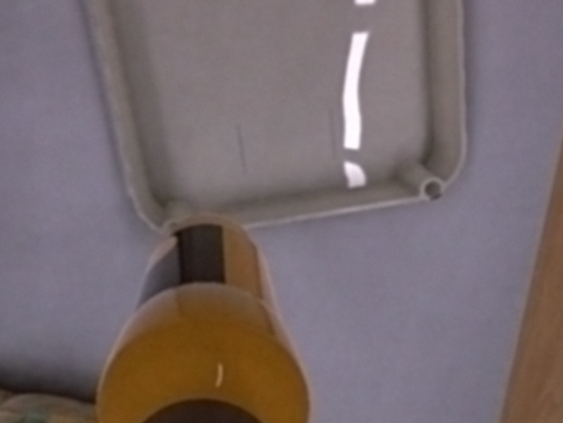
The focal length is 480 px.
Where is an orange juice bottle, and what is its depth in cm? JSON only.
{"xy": [206, 306], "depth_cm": 13.0}
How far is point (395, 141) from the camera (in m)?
0.310
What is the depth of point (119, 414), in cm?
11.9
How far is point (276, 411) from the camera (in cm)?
11.7
